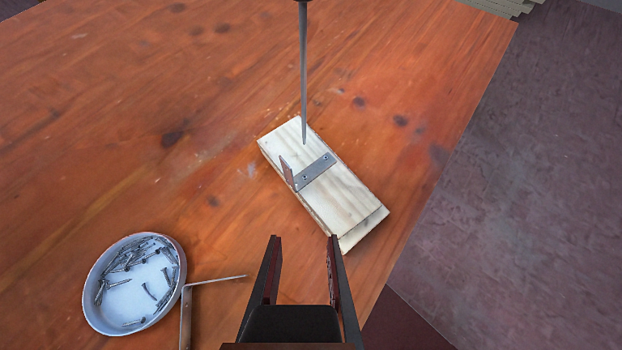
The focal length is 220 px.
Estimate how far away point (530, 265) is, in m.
1.004
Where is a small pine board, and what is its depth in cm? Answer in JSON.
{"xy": [340, 206], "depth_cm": 23.4}
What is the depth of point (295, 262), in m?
0.240
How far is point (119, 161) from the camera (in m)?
0.292
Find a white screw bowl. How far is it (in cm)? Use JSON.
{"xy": [110, 313], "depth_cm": 21.9}
